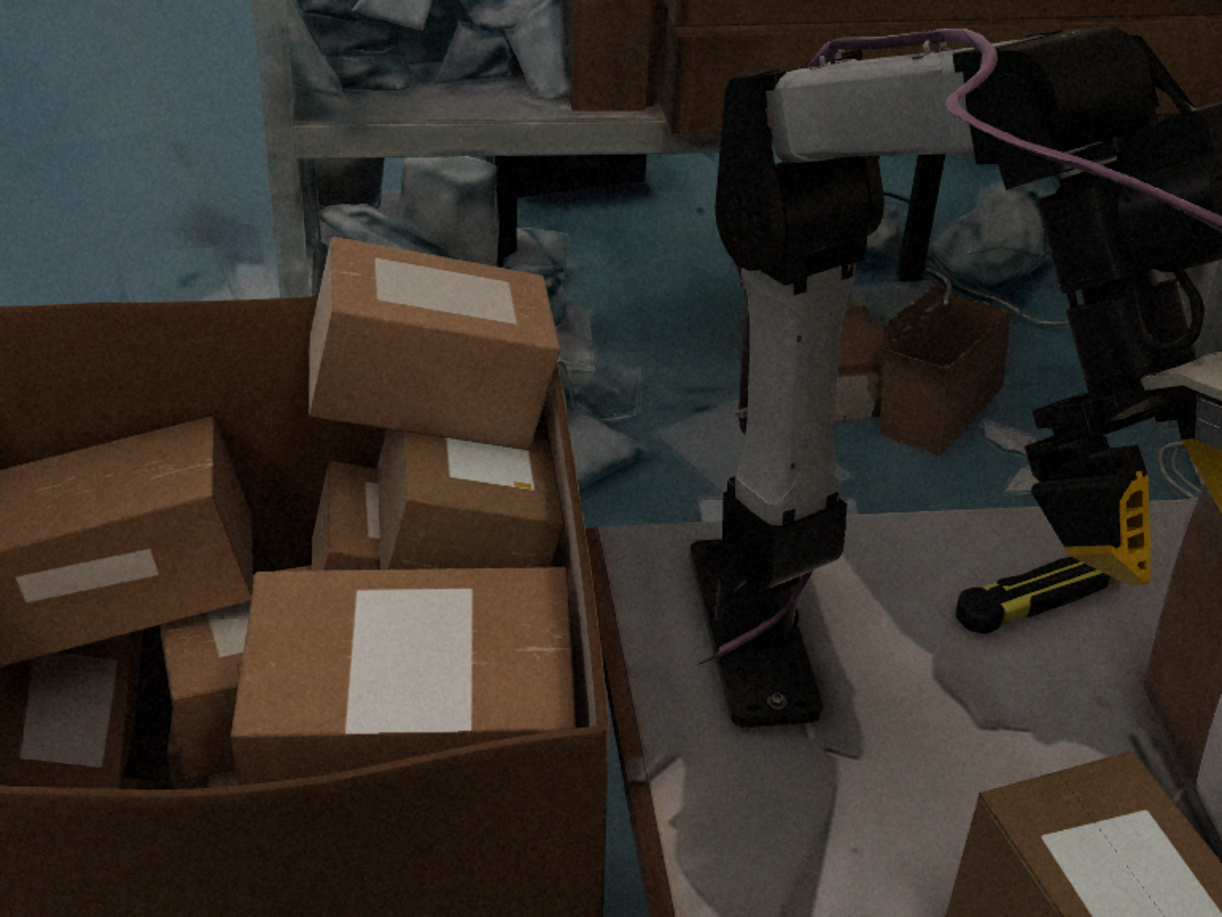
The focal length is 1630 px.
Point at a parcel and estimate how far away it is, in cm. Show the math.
Pixel: (93, 508)
Edges: (89, 447), (136, 631)
Size in pixels = sqrt((136 - 89)**2 + (631 - 447)**2) = 190 px
Physical size ~ 18.7 cm
Depth = focal length * physical size / size in pixels = 1630 * 18.7 / 190 = 160.4 cm
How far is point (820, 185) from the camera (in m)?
1.033
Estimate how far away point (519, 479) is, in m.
1.432
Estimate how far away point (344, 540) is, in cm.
147.2
